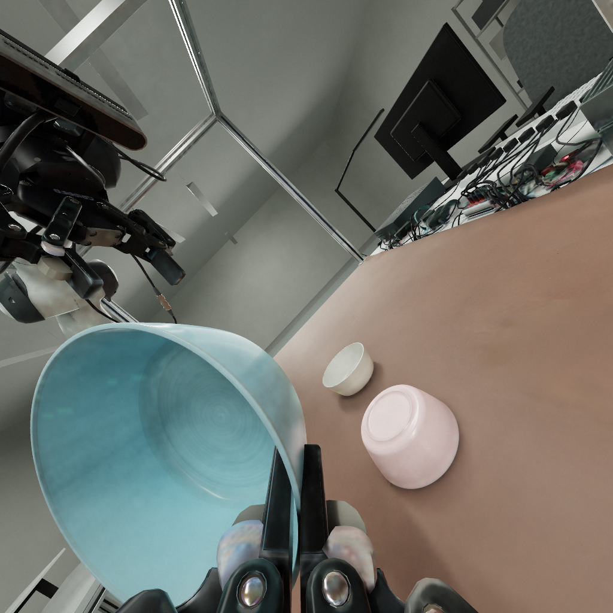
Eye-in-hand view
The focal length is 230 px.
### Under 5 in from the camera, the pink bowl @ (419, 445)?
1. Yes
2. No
2

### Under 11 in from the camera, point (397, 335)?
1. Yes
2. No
2

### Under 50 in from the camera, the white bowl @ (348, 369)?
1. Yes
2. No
1

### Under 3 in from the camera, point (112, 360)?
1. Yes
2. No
2

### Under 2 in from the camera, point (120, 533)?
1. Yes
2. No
2

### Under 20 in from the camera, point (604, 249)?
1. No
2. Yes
2

